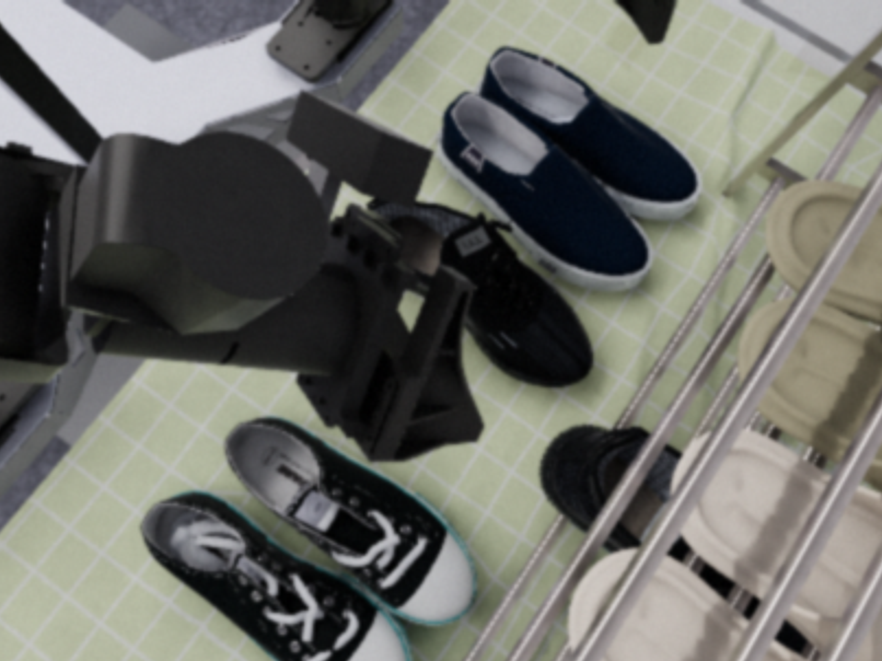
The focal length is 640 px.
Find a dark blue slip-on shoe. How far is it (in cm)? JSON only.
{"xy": [598, 248], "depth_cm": 64.3}
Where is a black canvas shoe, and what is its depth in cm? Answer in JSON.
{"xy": [441, 587], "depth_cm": 55.3}
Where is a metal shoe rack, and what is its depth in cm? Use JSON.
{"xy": [808, 541], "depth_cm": 31.1}
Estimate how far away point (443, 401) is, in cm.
34.5
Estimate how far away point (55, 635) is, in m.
0.585
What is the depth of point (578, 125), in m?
0.646
